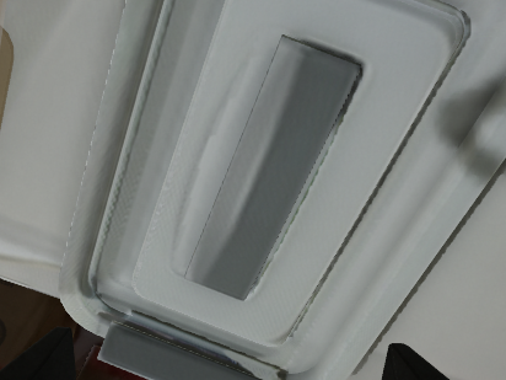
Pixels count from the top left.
To land the fingertips on the flat brown square seen at x=4, y=83, translate the gripper ten centimetres left, one centimetre up and fifteen centimetres forward.
Seen from the gripper's frame, the fingertips reach point x=318, y=117 by moving three centimetres right, one centimetre up and twelve centimetres forward.
Point x=403, y=244 sits fifteen centimetres from the gripper's fingertips.
